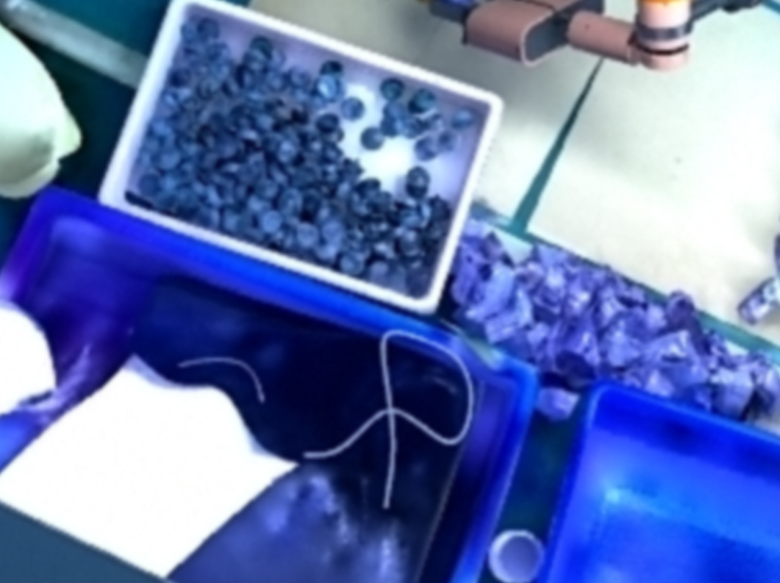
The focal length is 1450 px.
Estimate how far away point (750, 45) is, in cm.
181.3
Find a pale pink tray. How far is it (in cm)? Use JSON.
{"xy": [312, 48], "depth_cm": 168.5}
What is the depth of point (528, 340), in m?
1.637
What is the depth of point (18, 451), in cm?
156.6
